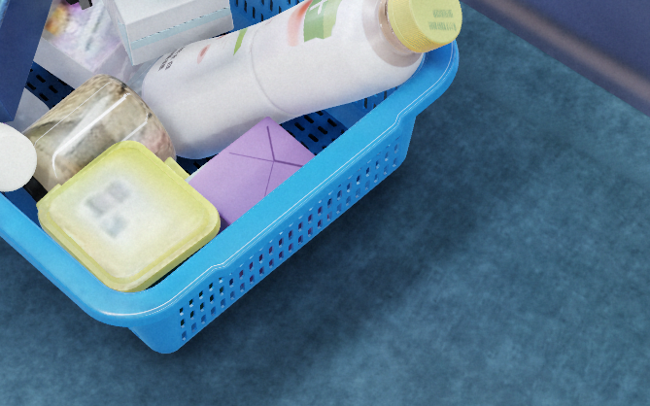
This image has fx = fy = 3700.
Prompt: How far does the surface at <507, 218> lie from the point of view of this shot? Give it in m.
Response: 2.14

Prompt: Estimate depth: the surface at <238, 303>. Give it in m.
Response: 2.13

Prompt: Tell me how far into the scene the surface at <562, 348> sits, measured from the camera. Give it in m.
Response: 2.08

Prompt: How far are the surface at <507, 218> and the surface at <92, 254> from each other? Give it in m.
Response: 0.25

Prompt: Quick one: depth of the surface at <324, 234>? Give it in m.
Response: 2.15

